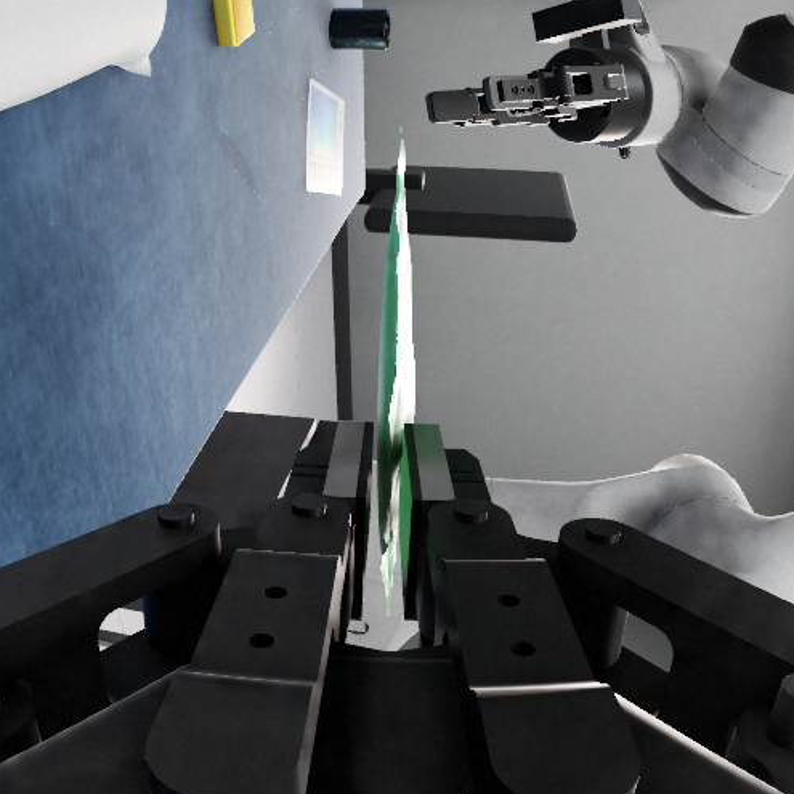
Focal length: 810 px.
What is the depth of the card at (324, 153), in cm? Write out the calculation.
True size ~ 9.1 cm
Edge pixels: (323, 192), (326, 88)
Size in the image = sqrt((326 - 323)**2 + (192 - 88)**2) = 104 px
Depth = focal length * true size / size in the image = 810 * 9.1 / 104 = 70.9 cm
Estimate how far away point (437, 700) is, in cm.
7.5
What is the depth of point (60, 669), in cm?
8.6
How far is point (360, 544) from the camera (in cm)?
12.2
